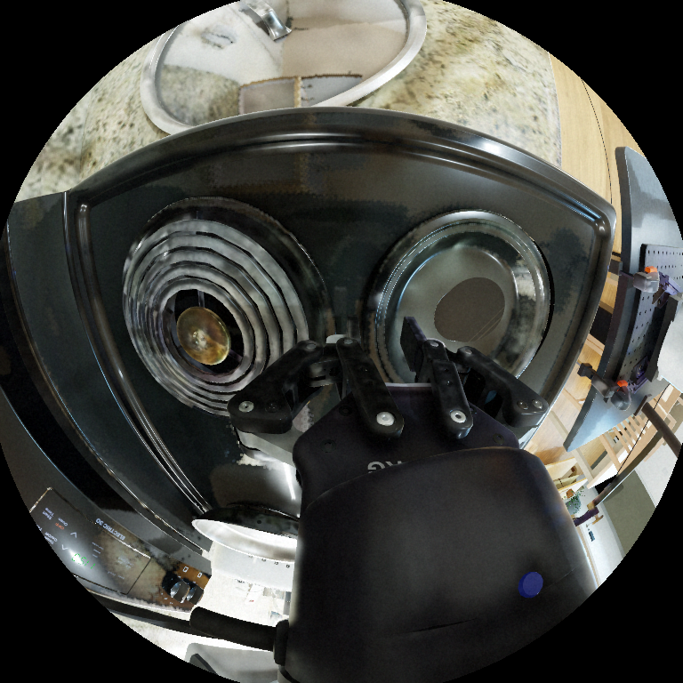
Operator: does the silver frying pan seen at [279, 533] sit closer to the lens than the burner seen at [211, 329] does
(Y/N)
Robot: N
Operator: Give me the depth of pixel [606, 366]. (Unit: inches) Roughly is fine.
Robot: The range from the camera to pixel [606, 366] is 9 in.
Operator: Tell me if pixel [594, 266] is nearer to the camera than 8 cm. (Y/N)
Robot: N
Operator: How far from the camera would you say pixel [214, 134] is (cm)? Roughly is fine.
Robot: From the viewpoint of this photo, pixel [214, 134] is 11 cm away.
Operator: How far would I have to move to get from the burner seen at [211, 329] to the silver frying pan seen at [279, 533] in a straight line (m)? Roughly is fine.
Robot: distance from the burner seen at [211, 329] to the silver frying pan seen at [279, 533] is roughly 0.34 m
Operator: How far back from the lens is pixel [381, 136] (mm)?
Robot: Looking through the camera, pixel [381, 136] is about 113 mm away.
